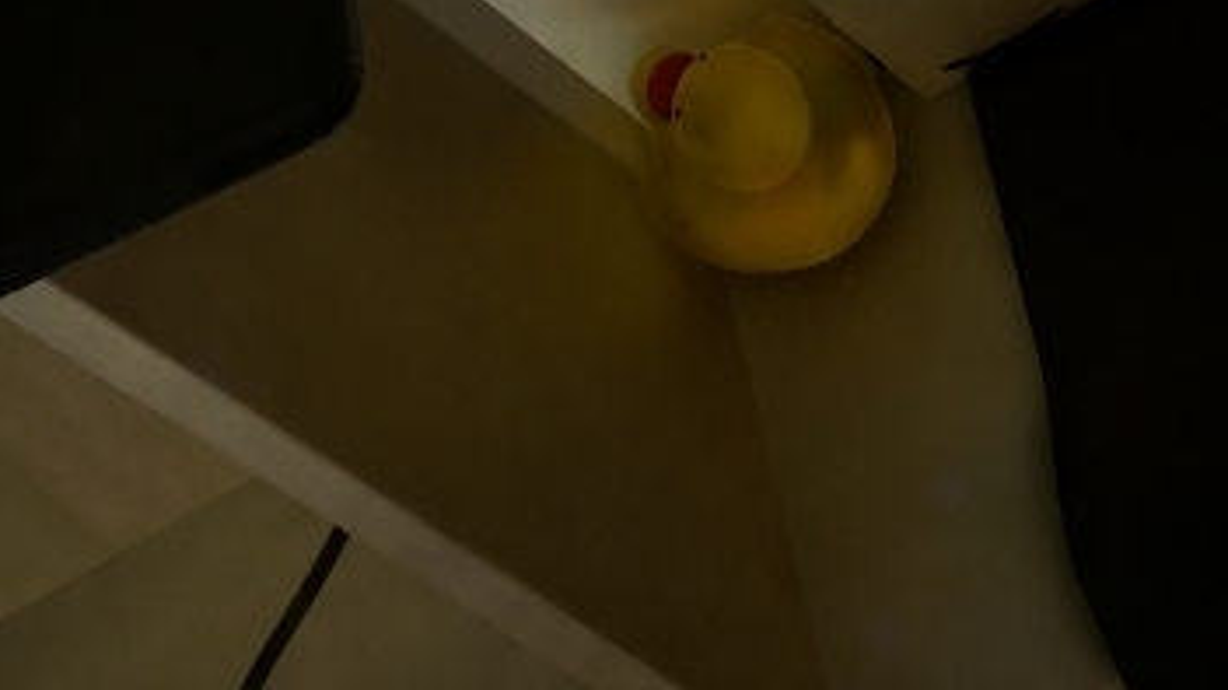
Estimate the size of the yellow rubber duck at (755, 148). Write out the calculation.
True size ≈ 7.9 cm
Edge pixels: (657, 175), (888, 112)
Apparent size = √((888 − 657)² + (175 − 112)²) = 239 px
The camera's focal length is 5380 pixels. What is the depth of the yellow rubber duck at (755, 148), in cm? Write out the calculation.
Distance = focal length × true size ÷ apparent size = 5380 × 7.9 ÷ 239 = 177.8 cm
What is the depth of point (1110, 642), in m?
1.617
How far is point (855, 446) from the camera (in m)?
1.717
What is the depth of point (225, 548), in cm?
186.1
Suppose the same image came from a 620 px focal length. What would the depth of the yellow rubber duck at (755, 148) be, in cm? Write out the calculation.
Distance = focal length × true size ÷ apparent size = 620 × 7.9 ÷ 239 = 20.5 cm
